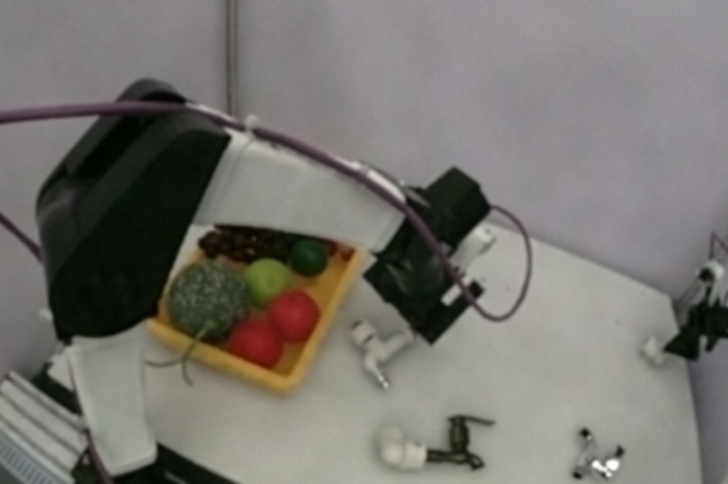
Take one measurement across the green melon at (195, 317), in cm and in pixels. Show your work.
True size ≈ 10.1 cm
Edge pixels: (165, 303), (231, 335)
Size in pixels = √((231 − 165)² + (335 − 303)²) = 73 px
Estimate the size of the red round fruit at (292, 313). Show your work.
True size ≈ 7.1 cm
Edge pixels: (276, 297), (312, 334)
Size in pixels = √((312 − 276)² + (334 − 297)²) = 52 px
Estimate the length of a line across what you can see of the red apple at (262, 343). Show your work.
True size ≈ 7.3 cm
Edge pixels: (233, 331), (283, 352)
Size in pixels = √((283 − 233)² + (352 − 331)²) = 54 px
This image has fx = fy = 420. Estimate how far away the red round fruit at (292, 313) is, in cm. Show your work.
Distance = focal length × true size ÷ size in pixels = 420 × 7.1 ÷ 52 = 57.3 cm
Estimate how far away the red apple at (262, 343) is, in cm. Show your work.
Distance = focal length × true size ÷ size in pixels = 420 × 7.3 ÷ 54 = 56.8 cm
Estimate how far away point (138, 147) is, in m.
0.169
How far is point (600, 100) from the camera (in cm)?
60.4
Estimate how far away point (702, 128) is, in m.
0.527
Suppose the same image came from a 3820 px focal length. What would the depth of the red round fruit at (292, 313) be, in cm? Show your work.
Distance = focal length × true size ÷ size in pixels = 3820 × 7.1 ÷ 52 = 521.6 cm
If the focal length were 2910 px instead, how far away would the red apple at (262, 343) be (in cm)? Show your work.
Distance = focal length × true size ÷ size in pixels = 2910 × 7.3 ÷ 54 = 393.4 cm
